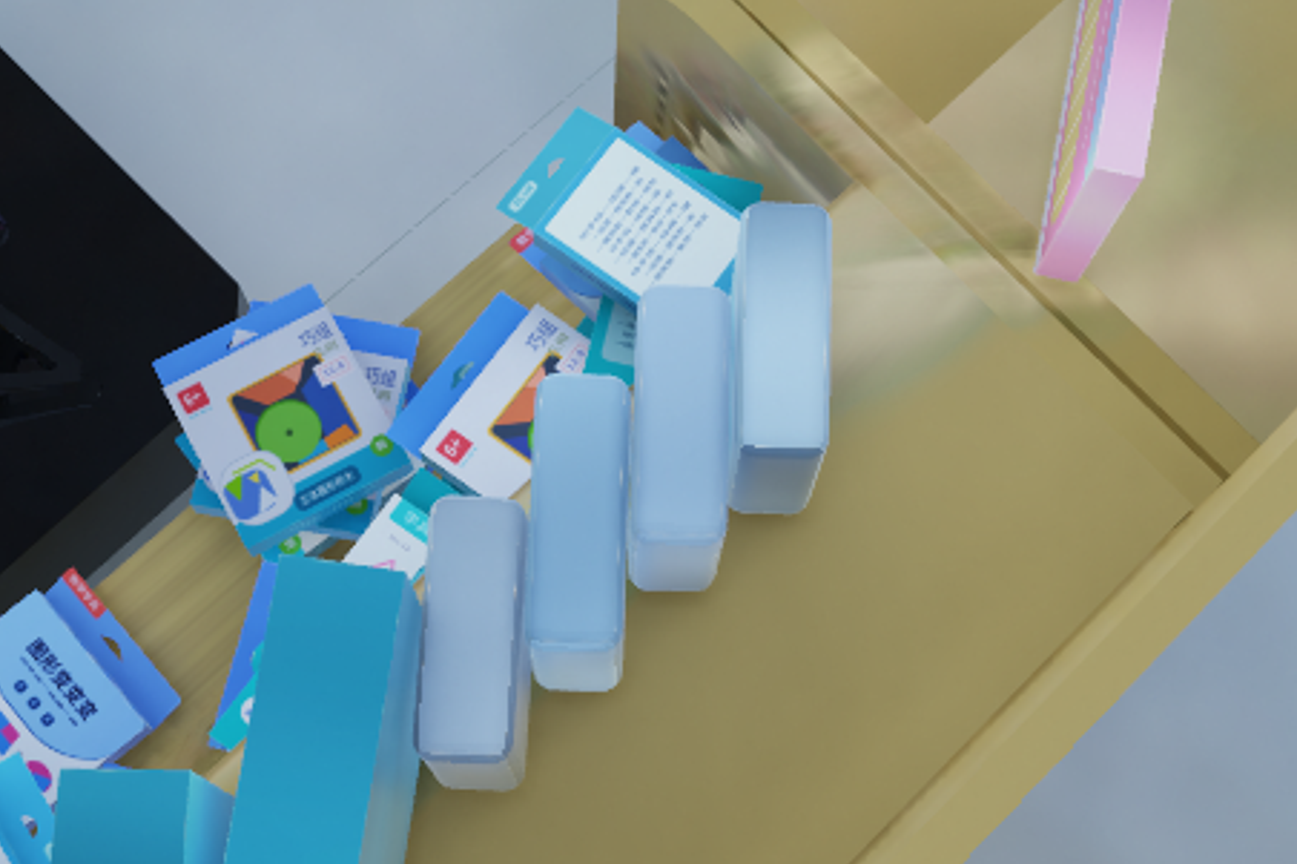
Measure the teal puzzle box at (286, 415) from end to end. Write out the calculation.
Actual size ≈ 11.4 cm
Opposite edges: (201, 460), (364, 374)
Apparent size = √((364 − 201)² + (460 − 374)²) = 184 px
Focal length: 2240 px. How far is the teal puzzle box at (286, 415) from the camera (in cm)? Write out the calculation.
Distance = focal length × actual size / apparent size = 2240 × 11.4 / 184 = 138.8 cm
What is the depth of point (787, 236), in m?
1.102
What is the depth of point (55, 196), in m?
2.276
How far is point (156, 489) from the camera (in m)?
2.329
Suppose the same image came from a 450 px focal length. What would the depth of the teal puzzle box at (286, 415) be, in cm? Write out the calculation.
Distance = focal length × actual size / apparent size = 450 × 11.4 / 184 = 27.9 cm
